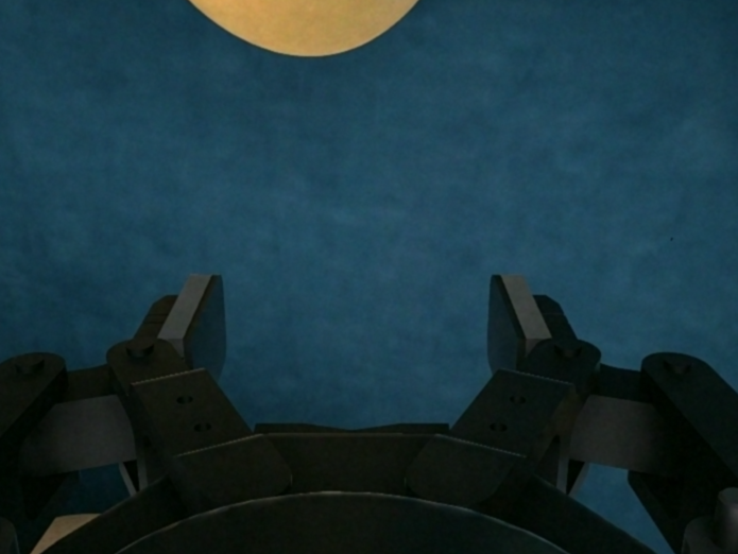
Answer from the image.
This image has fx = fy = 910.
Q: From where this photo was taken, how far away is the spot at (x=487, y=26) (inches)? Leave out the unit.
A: 14.3
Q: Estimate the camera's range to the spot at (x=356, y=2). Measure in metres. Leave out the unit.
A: 0.279
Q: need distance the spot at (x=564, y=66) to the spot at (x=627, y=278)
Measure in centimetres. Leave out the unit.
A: 10.3
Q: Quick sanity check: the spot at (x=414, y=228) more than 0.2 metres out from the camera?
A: Yes.
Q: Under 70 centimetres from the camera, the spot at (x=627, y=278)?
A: Yes.
